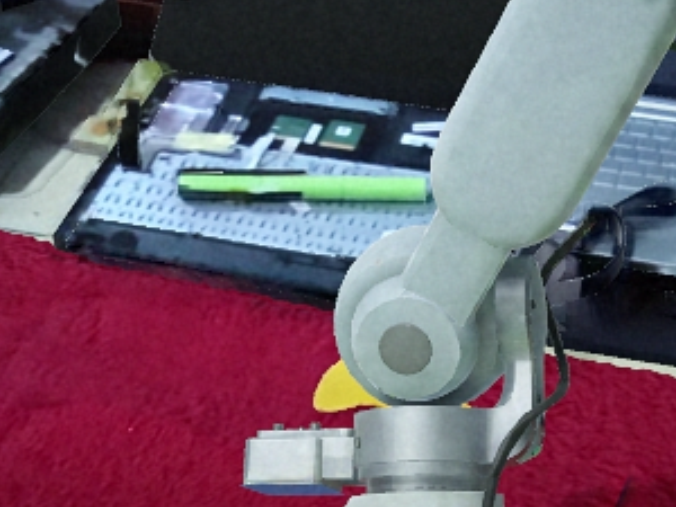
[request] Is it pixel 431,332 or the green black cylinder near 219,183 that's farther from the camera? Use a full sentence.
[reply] Between pixel 431,332 and the green black cylinder near 219,183, the greater distance from the camera belongs to the green black cylinder near 219,183.
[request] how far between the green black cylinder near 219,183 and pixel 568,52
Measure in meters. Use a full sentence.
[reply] The segment joining the green black cylinder near 219,183 and pixel 568,52 has a length of 0.544 meters.
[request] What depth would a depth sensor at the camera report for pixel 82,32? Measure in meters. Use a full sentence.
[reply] In this image, the depth of pixel 82,32 is roughly 1.269 meters.
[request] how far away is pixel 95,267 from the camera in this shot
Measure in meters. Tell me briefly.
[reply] The distance between the lens and pixel 95,267 is 1.130 meters.
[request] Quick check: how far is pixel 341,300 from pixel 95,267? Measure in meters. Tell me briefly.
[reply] The 3D distance between pixel 341,300 and pixel 95,267 comes to 0.434 meters.
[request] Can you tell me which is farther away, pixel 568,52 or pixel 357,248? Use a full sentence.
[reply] Out of pixel 568,52 and pixel 357,248, the one further from the camera is pixel 357,248.
